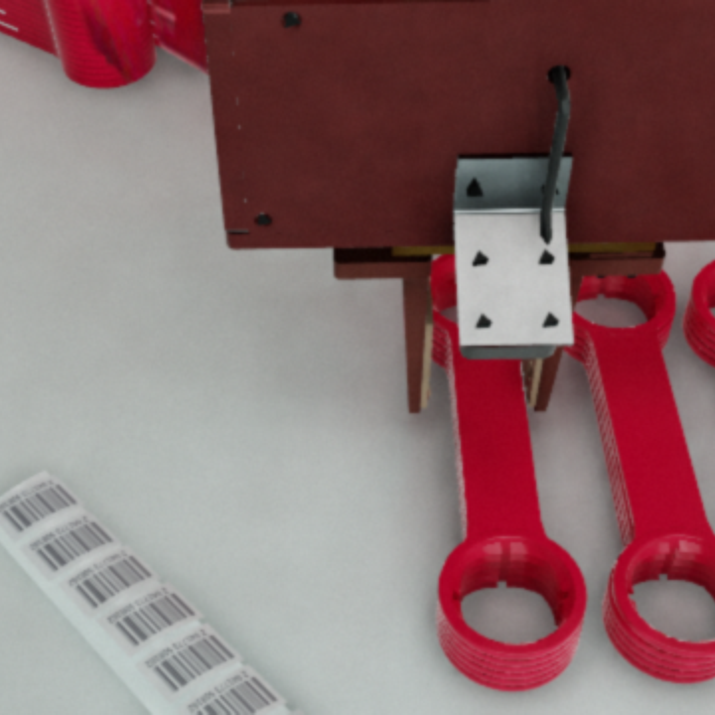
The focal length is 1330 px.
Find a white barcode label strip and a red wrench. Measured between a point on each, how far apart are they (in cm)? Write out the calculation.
White barcode label strip: at (78, 557), depth ≈ 39.1 cm
Red wrench: at (505, 435), depth ≈ 39.1 cm
Difference across the image ≈ 13.0 cm
Depth difference = 39.1 − 39.1 = 0.0 cm
Total distance = √(difference across the image² + depth difference²) = √(13.0² + 0.0²) = 13.0 cm
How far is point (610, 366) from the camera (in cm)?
41.2
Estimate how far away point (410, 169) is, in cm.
32.0
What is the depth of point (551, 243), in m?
0.33
